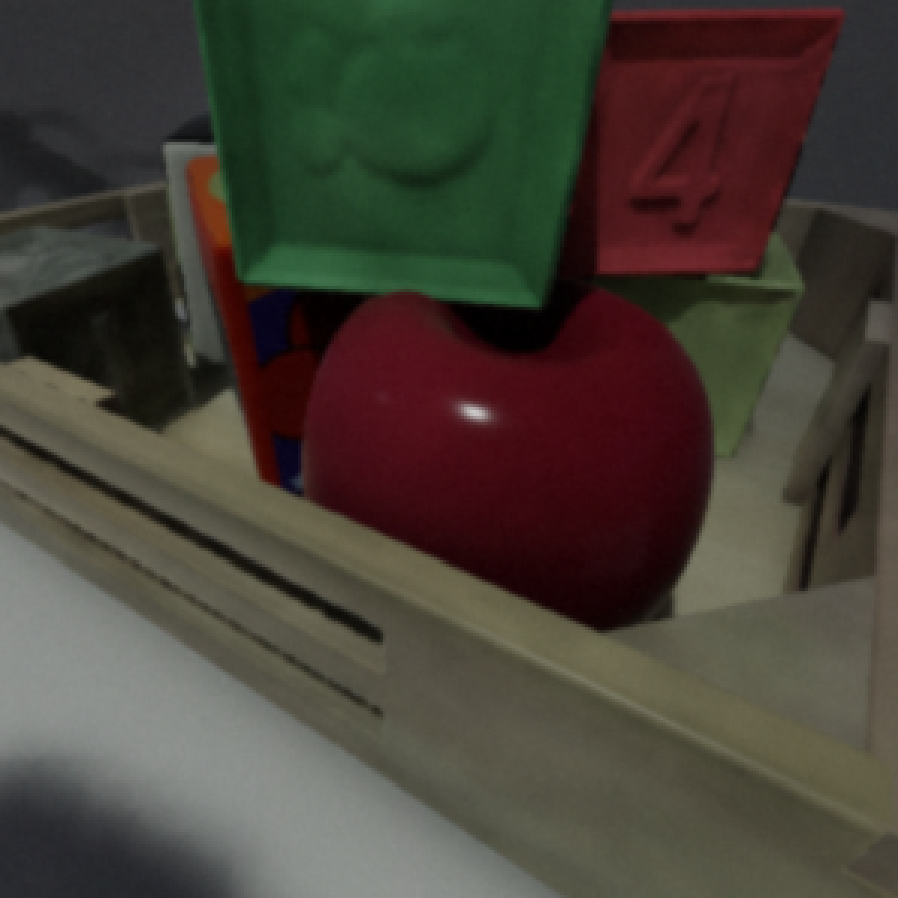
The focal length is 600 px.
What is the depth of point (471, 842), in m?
0.102
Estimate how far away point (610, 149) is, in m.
0.140
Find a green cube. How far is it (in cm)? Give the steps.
Location: (384, 91)
Edges: (202, 65), (599, 72)
Span in pixels = sqrt((599 - 202)**2 + (72 - 65)**2) = 397 px
True span ~ 5.3 cm
Depth = focal length * true span / span in pixels = 600 * 5.3 / 397 = 8.0 cm
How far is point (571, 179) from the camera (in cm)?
8.5
